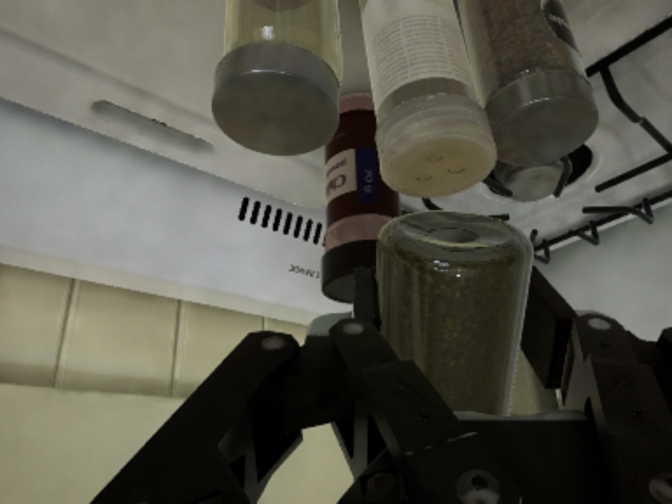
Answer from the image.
Tell me the distance between the spot at column 483, row 153 and the spot at column 632, row 79. Measure in inches.
Answer: 11.3 in
Tell me the distance between the spot at column 564, row 497 and the spot at column 287, row 496. Measure in inches.
Answer: 15.4 in
Tell me the distance between the spot at column 293, row 128 and the spot at column 629, row 20. Measure in inches.
Answer: 10.1 in
Which sits further from the lens, the spot at column 483, row 153 or the spot at column 105, row 412?
Answer: the spot at column 105, row 412
